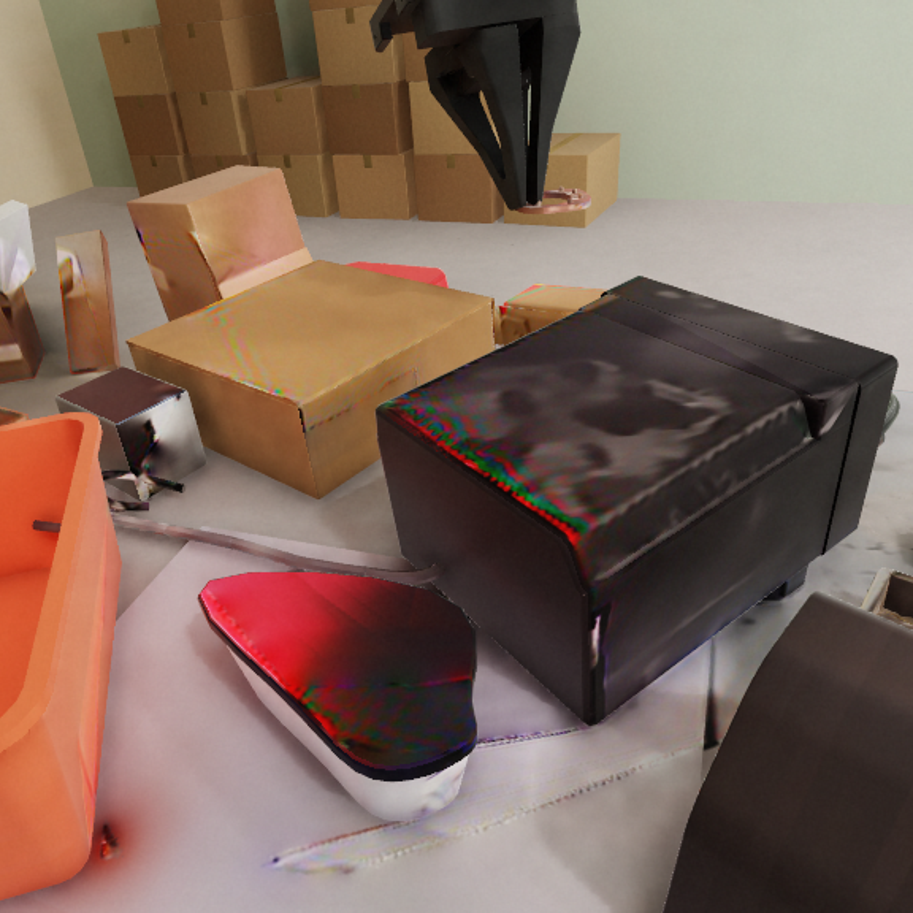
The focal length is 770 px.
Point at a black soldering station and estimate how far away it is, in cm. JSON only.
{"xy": [688, 485], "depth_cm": 23.0}
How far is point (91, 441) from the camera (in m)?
0.305
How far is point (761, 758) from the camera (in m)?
0.156
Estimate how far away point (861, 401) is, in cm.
25.4
